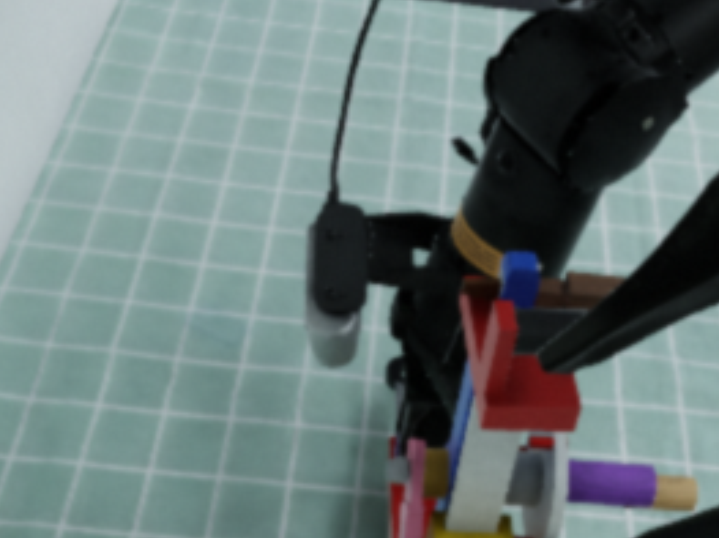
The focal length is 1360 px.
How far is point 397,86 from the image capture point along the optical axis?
111.2cm

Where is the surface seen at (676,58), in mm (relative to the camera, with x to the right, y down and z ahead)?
(132, -87, 569)

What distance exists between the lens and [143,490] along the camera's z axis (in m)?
0.755

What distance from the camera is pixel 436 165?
1029 millimetres

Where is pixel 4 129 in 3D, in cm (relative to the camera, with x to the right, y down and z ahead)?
(-22.3, -8.6, 88.8)

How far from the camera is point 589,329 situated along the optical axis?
34.9cm

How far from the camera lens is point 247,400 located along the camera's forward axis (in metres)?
0.816

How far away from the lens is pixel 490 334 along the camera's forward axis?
0.433 meters

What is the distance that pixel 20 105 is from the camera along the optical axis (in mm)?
920

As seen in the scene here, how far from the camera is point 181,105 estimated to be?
3.488 feet

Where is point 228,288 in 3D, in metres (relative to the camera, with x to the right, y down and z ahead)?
(-0.085, 0.013, 0.898)

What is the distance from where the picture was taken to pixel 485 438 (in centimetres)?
49.2
